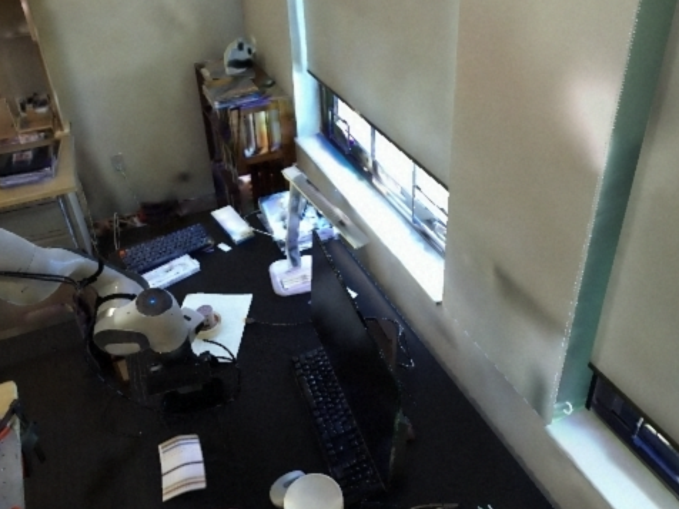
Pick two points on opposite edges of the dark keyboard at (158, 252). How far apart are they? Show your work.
True size ≈ 31.1 cm
Edges: (124, 265), (209, 234)
Size in pixels = √((209 - 124)² + (265 - 234)²) = 90 px
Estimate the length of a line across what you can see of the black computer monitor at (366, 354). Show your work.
True size ≈ 54.7 cm
Edges: (312, 231), (405, 444)
Size in pixels = √((405 - 312)² + (444 - 231)²) = 232 px
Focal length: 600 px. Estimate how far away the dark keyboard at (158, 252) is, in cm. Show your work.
Distance from the camera = focal length · true size / size in pixels = 600 · 31.1 / 90 = 207.3 cm
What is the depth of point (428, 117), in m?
1.767
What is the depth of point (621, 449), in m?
1.358
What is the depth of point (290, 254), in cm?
201.2
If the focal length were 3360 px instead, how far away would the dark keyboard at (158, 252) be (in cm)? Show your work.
Distance from the camera = focal length · true size / size in pixels = 3360 · 31.1 / 90 = 1161.1 cm
